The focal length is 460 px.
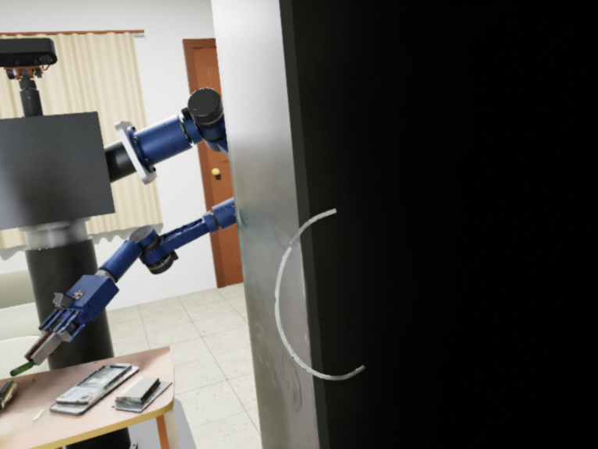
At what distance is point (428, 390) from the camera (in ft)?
2.272

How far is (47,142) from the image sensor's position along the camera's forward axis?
1.006 m

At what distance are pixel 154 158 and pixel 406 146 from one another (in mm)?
718

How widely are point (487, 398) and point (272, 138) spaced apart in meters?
0.528

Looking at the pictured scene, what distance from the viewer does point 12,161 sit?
3.222 ft

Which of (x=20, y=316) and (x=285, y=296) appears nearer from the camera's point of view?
(x=285, y=296)

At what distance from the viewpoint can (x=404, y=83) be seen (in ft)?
2.029

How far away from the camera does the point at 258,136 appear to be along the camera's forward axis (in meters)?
0.706

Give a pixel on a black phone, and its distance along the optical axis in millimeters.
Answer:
[80,394], 731 millimeters

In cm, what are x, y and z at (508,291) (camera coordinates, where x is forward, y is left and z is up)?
(72.6, -32.5, -10.5)

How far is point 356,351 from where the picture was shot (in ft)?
2.098

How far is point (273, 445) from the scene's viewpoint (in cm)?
90.6

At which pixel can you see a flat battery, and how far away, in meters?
(128,407), 0.702 meters

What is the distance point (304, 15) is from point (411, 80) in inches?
6.70

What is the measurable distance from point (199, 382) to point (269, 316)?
5.698ft

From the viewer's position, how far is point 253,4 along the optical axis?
0.637m

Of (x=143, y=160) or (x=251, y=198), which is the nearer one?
(x=251, y=198)

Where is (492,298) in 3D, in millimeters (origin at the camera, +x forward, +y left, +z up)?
(716, -296, -113)

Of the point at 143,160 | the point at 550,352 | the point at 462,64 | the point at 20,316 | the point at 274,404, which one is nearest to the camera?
the point at 462,64
